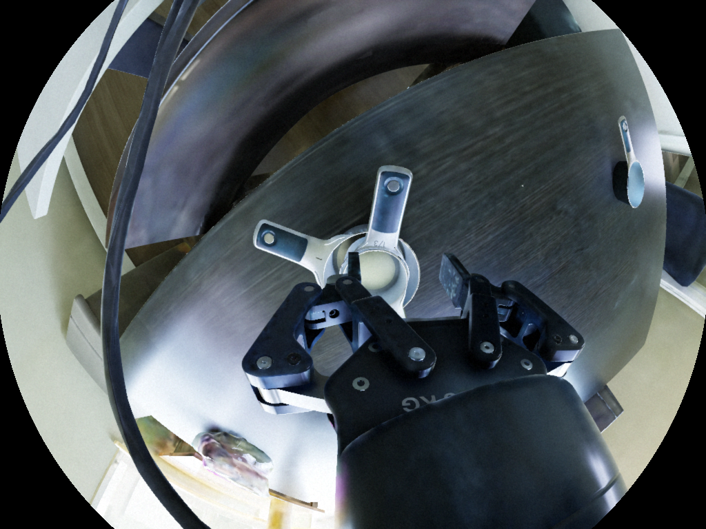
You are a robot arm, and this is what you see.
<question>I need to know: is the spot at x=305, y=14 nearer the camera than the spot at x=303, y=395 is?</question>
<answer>no</answer>
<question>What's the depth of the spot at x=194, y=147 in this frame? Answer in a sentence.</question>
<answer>In camera coordinates, the spot at x=194, y=147 has a depth of 161 millimetres.</answer>
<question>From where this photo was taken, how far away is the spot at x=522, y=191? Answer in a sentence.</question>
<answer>The distance between the lens and the spot at x=522, y=191 is 224 millimetres.</answer>
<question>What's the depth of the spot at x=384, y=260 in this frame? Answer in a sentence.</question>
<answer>The picture puts the spot at x=384, y=260 at a depth of 233 millimetres.</answer>
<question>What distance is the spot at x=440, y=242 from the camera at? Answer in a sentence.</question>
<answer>By my estimate, the spot at x=440, y=242 is 248 millimetres from the camera.</answer>
